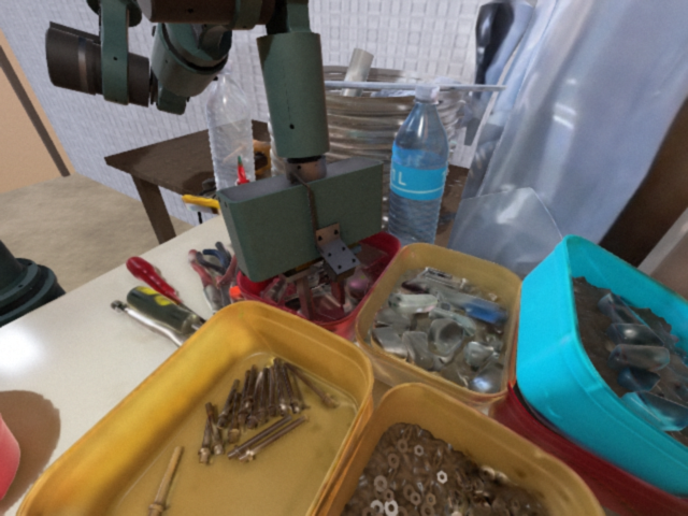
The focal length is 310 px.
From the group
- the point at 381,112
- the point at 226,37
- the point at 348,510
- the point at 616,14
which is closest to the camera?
the point at 348,510

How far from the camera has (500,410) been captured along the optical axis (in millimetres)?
282

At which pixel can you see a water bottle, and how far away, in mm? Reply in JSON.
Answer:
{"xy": [425, 175], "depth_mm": 428}

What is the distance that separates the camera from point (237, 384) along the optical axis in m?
0.295

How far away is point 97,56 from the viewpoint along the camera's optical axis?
352mm

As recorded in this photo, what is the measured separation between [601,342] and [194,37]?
446mm

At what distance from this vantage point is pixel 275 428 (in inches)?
10.29

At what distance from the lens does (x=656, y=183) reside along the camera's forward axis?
355mm

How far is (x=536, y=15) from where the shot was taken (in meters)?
0.518

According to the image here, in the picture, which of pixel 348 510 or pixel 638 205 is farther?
pixel 638 205

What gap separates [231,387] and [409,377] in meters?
0.172

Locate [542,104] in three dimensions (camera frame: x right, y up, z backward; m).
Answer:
(0.248, 0.192, -0.383)

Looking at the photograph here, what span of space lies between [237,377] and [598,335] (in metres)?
0.355

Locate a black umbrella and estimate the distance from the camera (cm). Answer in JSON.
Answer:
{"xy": [491, 53], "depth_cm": 55.9}

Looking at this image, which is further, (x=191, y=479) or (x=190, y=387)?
(x=190, y=387)

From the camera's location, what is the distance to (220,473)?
0.796ft

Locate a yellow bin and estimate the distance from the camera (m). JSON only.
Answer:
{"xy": [563, 499], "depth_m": 0.226}

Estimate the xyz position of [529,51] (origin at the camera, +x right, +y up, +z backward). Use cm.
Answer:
(32.4, 36.2, -53.5)

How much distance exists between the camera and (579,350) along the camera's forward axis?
21.1 cm

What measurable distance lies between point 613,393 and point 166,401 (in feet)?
1.064
